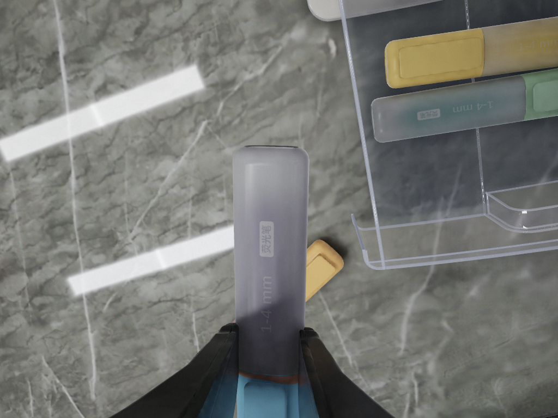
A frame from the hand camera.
Please tell me the depth of the yellow highlighter near 505,53 as seen from the camera. Use mm. Leave out the unit. 200
How far off is the spot at 508,393 from whoever took this picture in mm? Leave out the unit. 286
Relative to the camera, is the spot at 442,370 nearer than the spot at 79,29? Yes or no? No.
Please report the distance between the lens and the spot at 18,143. Use mm. Leave out the unit. 260
How much distance lies between the spot at 548,288 and the yellow highlighter near 505,53, point to point in mm? Leave out the unit. 152
What depth would a depth sensor at the camera report for the spot at 522,325 in mm? Leave out the unit. 270
